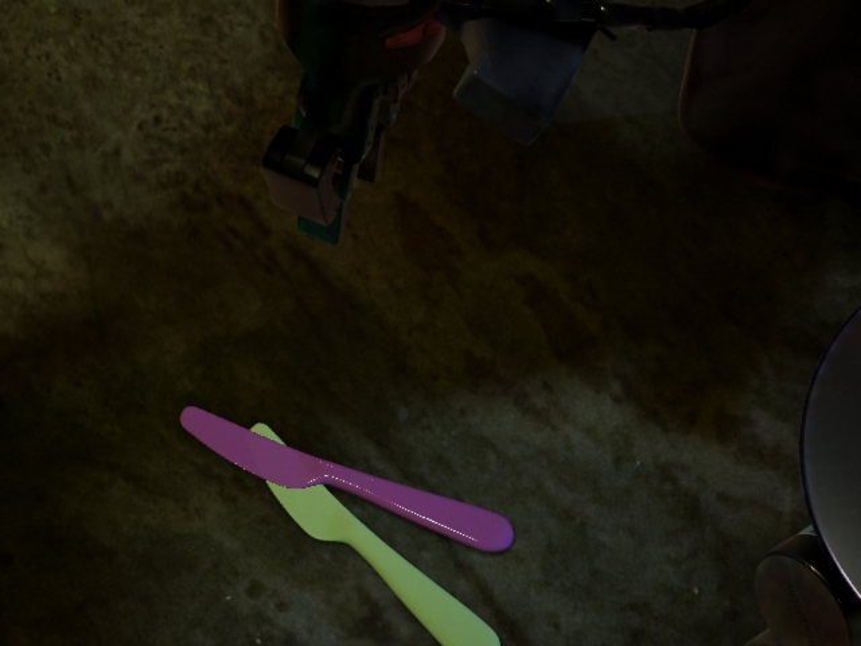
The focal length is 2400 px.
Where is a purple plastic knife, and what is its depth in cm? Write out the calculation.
Position in the image: (493, 530)
Edge pixels: (181, 426), (512, 543)
Apparent size = sqrt((512 - 181)^2 + (543 - 426)^2) = 351 px
True size ≈ 17.2 cm
Distance = focal length * true size / apparent size = 2400 * 17.2 / 351 = 117.6 cm
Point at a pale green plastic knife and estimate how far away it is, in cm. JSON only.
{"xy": [416, 596], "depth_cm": 110.4}
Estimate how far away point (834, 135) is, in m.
1.211
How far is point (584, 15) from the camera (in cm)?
95.9
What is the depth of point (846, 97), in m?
1.194
